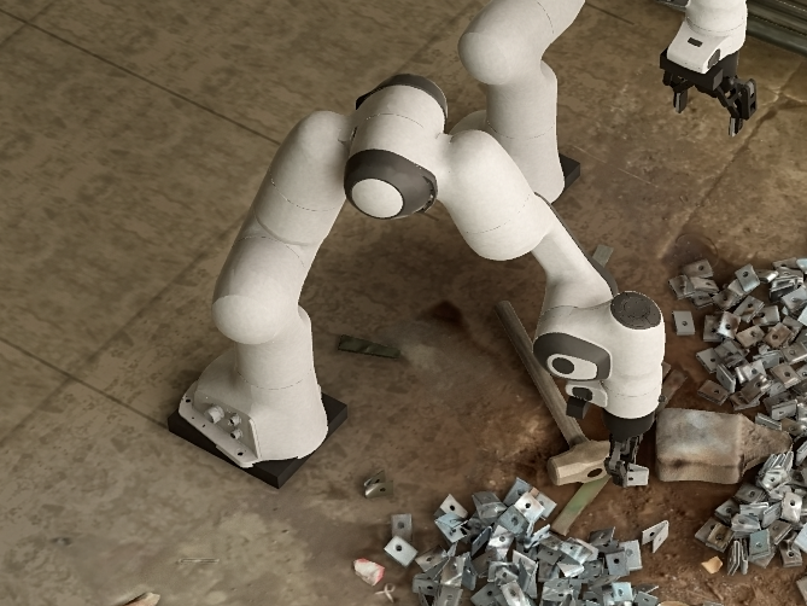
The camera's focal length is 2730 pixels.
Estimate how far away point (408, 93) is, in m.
3.562
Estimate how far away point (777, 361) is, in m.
4.208
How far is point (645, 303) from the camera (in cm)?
372.4
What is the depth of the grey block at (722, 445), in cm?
420.9
